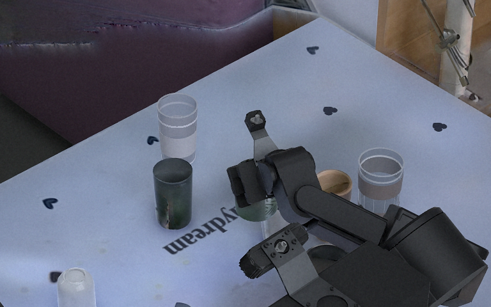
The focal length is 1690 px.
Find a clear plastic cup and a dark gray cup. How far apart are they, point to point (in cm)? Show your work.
Clear plastic cup: pixel (179, 111), depth ~ 310.6 cm
Dark gray cup: pixel (175, 174), depth ~ 297.7 cm
Offset in the image plane ~ 11.4 cm
Depth offset = 310.6 - 297.7 = 12.9 cm
Straight-line distance = sqrt(offset in the image plane**2 + depth offset**2) = sqrt(11.4**2 + 12.9**2) = 17.2 cm
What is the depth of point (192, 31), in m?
3.627
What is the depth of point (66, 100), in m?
4.134
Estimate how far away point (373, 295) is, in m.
2.145
